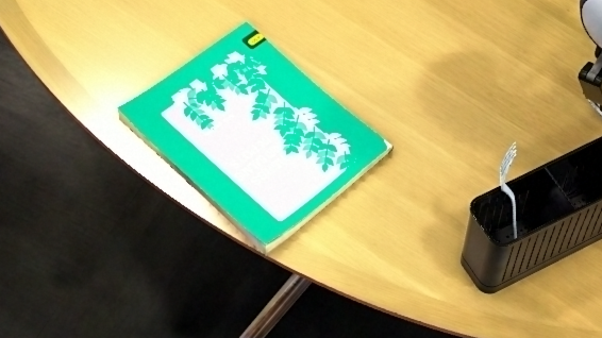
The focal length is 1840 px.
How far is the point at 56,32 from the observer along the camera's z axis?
2074 millimetres

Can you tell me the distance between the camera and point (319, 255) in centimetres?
192.8

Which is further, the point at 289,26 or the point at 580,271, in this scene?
the point at 289,26

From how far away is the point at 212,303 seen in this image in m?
2.51

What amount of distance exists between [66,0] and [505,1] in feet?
1.65

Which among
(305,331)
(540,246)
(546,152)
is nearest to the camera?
(540,246)

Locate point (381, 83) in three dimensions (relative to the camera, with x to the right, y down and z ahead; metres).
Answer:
(0.089, -0.095, 2.047)

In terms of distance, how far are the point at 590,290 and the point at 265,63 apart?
44.2 centimetres

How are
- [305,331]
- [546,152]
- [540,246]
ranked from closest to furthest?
[540,246] → [546,152] → [305,331]

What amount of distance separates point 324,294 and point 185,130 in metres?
0.59

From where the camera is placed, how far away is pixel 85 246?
2546mm

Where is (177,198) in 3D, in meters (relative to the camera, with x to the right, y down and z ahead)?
(-0.132, 0.031, 1.962)

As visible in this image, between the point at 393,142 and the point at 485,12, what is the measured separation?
0.694 feet

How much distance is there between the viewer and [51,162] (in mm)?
2616

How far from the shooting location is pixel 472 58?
2.07 metres

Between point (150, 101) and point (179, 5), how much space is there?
144 millimetres

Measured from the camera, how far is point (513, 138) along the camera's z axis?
201.1cm

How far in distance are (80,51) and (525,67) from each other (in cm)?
49.9

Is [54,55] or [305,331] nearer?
[54,55]

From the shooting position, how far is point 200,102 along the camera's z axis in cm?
201.6

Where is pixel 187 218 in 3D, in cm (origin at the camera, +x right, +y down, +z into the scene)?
(-15.8, 6.9, 257.5)

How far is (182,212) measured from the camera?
8.464 ft
